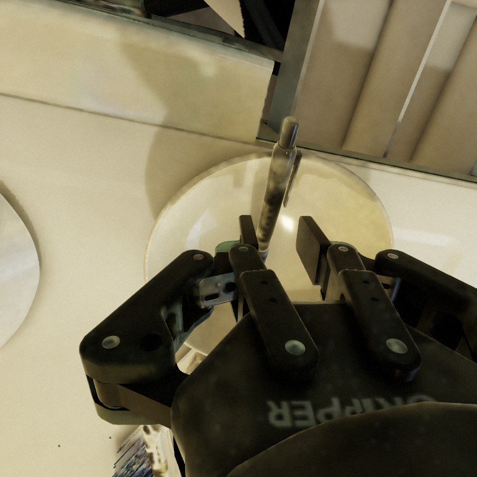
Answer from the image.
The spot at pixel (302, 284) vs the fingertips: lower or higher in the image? lower
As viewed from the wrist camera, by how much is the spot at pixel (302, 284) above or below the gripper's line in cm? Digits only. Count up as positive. -6.1
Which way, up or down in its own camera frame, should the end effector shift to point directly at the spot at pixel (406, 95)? up
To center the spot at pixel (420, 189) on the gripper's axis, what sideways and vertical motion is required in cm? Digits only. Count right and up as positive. [11.0, 0.8]
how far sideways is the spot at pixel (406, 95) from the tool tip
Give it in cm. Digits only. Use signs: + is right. 11.0
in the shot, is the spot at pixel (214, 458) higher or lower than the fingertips lower
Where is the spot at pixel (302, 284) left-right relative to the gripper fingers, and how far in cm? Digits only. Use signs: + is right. 3.0
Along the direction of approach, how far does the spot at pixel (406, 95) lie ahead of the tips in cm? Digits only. 9.1
